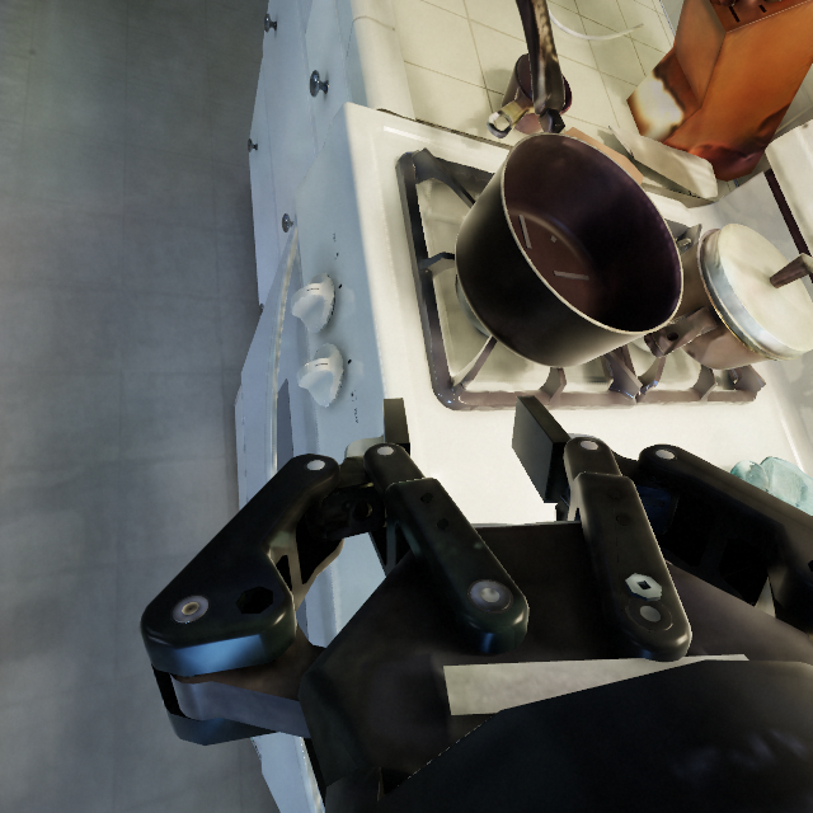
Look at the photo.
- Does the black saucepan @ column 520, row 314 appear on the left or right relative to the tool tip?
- Right
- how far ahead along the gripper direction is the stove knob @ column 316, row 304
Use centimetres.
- 28.2cm
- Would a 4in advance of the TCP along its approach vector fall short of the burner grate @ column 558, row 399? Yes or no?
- Yes
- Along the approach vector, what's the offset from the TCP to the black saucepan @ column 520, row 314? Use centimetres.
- 19.1cm
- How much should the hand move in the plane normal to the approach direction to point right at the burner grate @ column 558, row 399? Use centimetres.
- Right: 13.5cm, down: 9.2cm
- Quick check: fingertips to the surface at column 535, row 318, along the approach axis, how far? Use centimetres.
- 18.4cm
